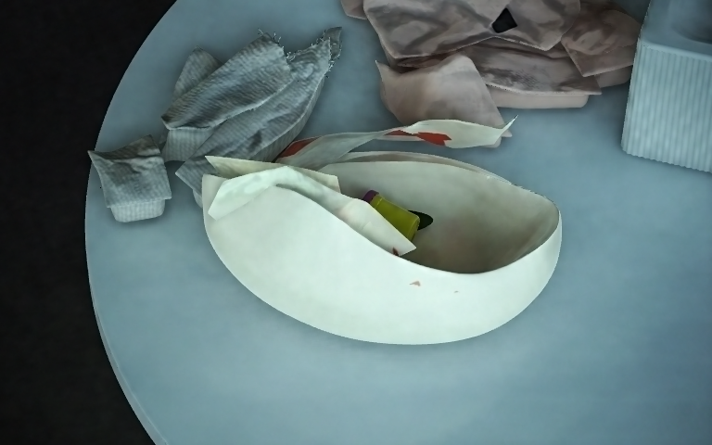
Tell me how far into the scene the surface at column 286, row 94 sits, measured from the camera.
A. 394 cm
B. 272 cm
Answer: B
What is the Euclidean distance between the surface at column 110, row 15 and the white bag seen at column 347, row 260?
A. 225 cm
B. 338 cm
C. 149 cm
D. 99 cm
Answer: C
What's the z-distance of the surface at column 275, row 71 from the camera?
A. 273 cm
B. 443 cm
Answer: A
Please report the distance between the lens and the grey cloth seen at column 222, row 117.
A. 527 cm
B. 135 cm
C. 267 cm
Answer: C
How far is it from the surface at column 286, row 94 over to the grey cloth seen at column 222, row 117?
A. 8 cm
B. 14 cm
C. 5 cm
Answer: A
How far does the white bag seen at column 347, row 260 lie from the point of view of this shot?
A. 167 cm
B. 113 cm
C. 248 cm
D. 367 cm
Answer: C
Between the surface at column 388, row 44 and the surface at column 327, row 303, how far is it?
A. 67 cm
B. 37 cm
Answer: B
